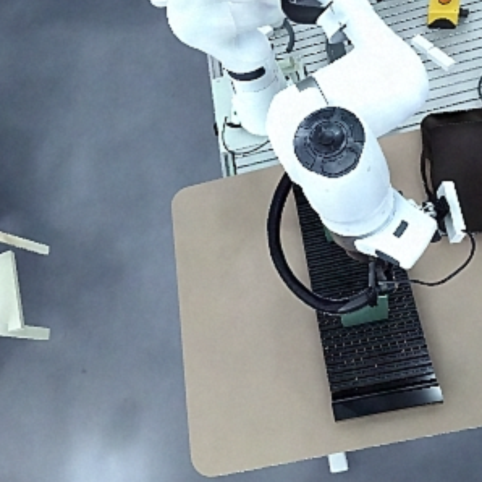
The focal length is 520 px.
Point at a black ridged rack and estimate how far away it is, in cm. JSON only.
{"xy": [348, 403], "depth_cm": 85.7}
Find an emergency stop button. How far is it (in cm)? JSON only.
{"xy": [439, 16], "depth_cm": 131.8}
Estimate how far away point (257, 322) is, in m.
0.999
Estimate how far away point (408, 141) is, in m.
1.093
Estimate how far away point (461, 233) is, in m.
0.621
